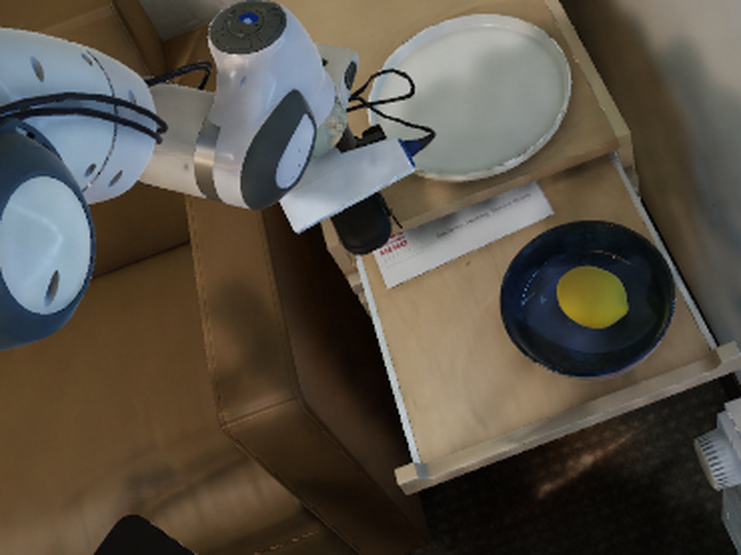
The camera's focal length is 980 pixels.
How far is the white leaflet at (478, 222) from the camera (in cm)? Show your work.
Real span ≈ 22.3 cm
Opposite edges: (378, 267), (544, 193)
Apparent span = √((544 − 378)² + (267 − 193)²) = 182 px
Depth = focal length × real span / apparent span = 980 × 22.3 / 182 = 120.1 cm
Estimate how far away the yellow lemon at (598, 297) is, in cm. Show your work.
Real span ≈ 7.4 cm
Opposite edges: (557, 297), (626, 297)
Apparent span = 626 − 557 = 69 px
Depth = focal length × real span / apparent span = 980 × 7.4 / 69 = 105.1 cm
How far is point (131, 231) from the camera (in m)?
1.59
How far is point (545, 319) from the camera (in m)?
1.09
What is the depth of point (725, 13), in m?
1.01
